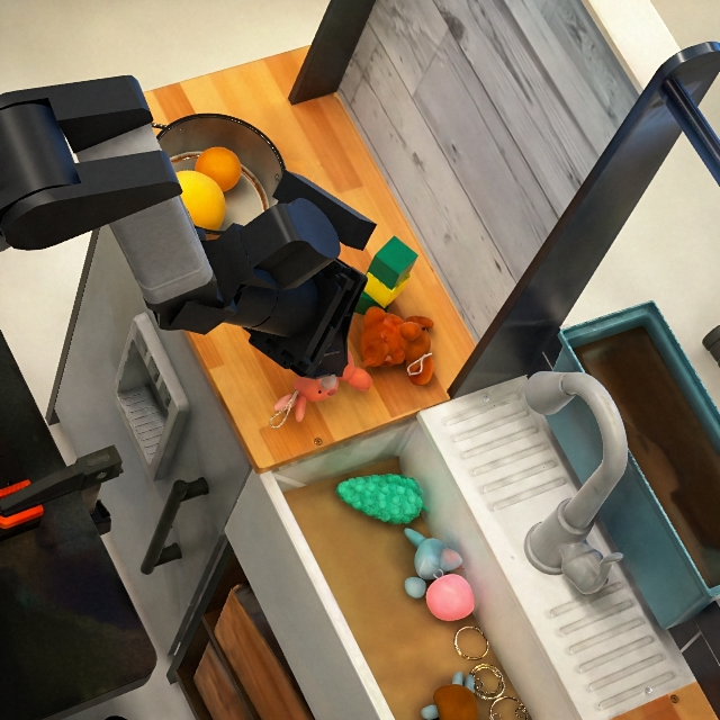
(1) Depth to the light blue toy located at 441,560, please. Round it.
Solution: approx. 7ft
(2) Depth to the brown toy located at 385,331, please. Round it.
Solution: approx. 7ft
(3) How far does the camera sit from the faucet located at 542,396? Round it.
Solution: approx. 6ft
